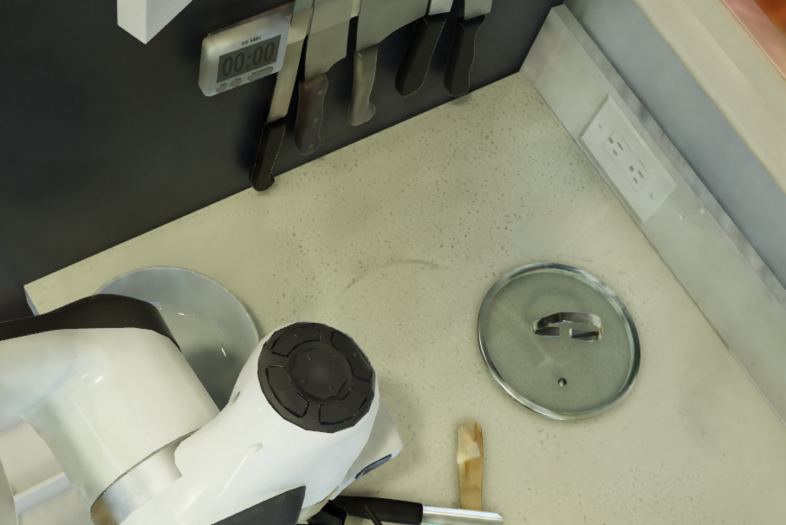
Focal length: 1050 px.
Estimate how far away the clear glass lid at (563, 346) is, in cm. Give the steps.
Physical size ≈ 18.0 cm
Edges: (497, 280), (620, 402)
Size in the image = sqrt((620 - 497)^2 + (402 - 280)^2) = 173 px
Distance = focal length * physical size / size in the image = 1050 * 18.0 / 173 = 109.2 cm
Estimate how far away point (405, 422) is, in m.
1.05
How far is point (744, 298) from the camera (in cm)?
109.1
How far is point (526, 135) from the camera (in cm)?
120.8
